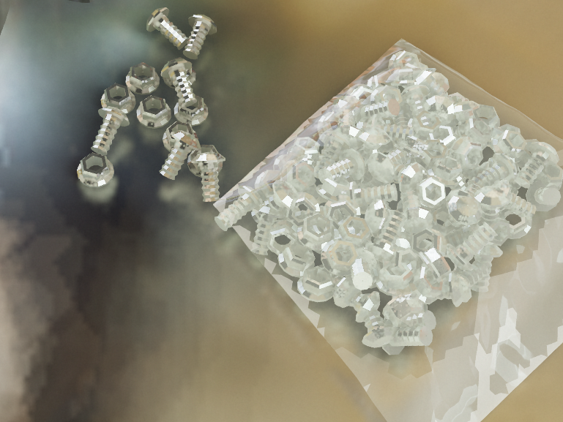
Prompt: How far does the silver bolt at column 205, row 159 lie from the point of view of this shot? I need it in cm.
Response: About 24.2 cm

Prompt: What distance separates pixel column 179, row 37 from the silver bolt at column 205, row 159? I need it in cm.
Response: About 5.6 cm

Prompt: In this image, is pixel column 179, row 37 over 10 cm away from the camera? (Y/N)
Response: Y

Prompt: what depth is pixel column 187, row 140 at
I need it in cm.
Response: About 24.4 cm

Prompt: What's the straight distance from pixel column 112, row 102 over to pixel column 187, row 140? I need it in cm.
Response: About 3.3 cm

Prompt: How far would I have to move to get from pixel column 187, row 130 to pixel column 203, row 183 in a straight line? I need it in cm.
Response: About 2.2 cm

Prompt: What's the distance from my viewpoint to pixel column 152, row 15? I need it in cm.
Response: About 27.3 cm

